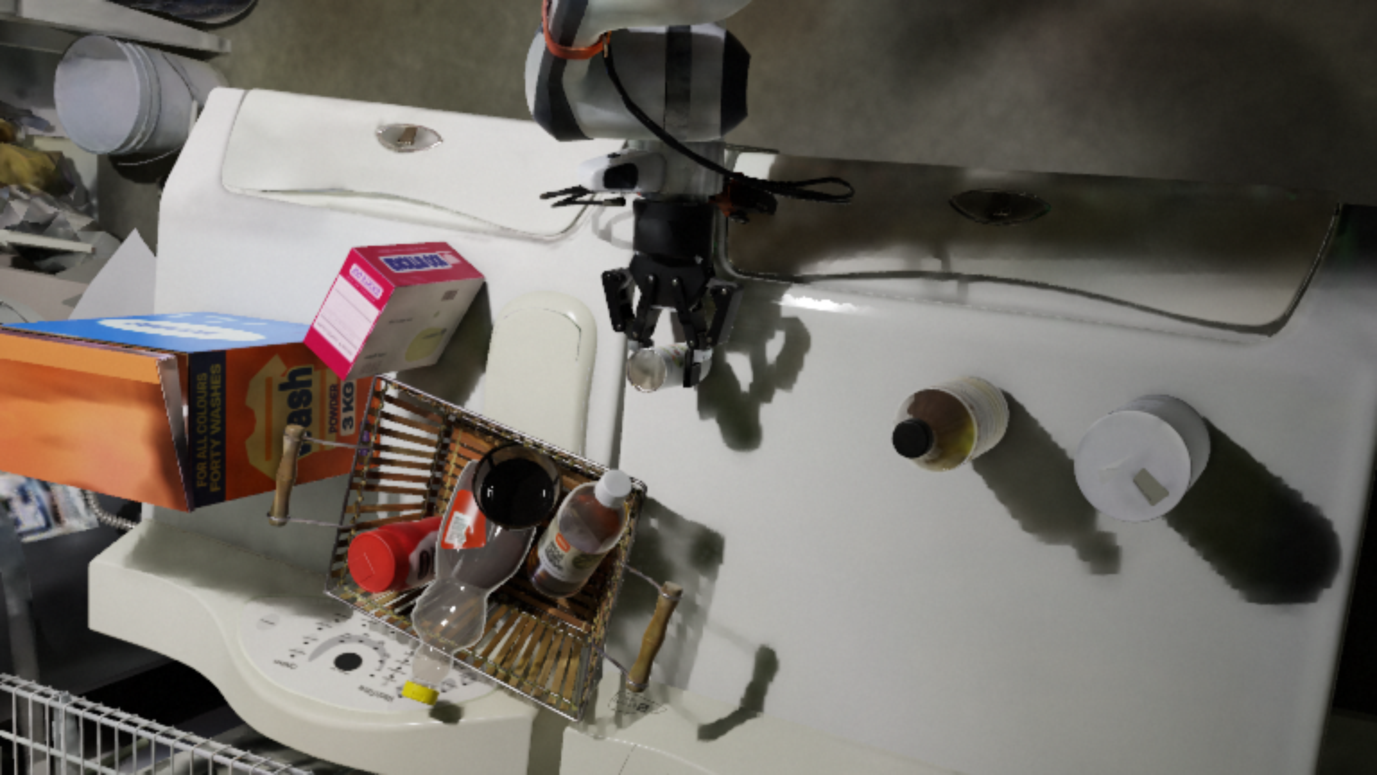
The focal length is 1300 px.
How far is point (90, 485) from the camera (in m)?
1.302
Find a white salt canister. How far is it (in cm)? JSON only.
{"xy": [667, 370], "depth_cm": 117.4}
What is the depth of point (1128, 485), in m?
0.980
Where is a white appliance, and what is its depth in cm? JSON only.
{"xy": [1266, 243], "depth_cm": 108.9}
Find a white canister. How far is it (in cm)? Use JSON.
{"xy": [1153, 476], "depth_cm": 97.1}
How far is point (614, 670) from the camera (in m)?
1.371
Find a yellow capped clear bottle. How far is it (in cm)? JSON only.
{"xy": [465, 580], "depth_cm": 130.9}
